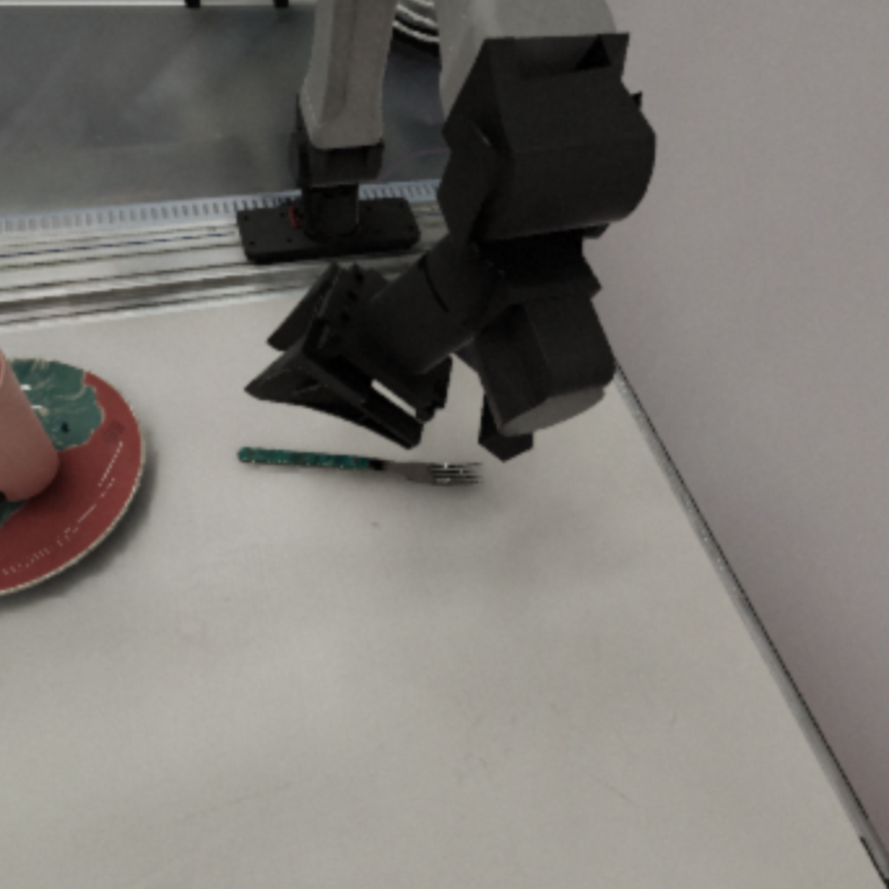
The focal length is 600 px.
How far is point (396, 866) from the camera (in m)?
0.41
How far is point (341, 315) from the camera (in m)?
0.36
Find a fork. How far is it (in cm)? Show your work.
Pixel: (269, 456)
Opposite edges: (236, 453), (471, 478)
Size in pixels = √((471 − 236)² + (478 − 453)²) = 236 px
Real size ≈ 21.3 cm
Depth = focal length × real size / size in pixels = 600 × 21.3 / 236 = 54.2 cm
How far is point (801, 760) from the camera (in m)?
0.48
